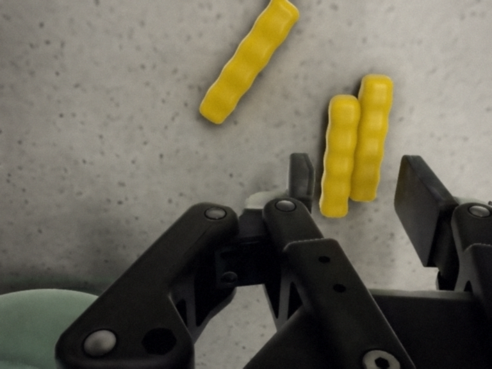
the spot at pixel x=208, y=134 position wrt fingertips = Left by 55 mm / up by 2 mm / forward by 32 mm.
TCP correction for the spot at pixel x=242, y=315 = Left by 41 mm / down by 100 mm.
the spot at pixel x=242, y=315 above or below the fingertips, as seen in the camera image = Below.
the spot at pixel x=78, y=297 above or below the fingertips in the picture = Below.
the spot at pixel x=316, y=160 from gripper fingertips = 34 mm.
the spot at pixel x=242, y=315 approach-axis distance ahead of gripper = 32 mm.
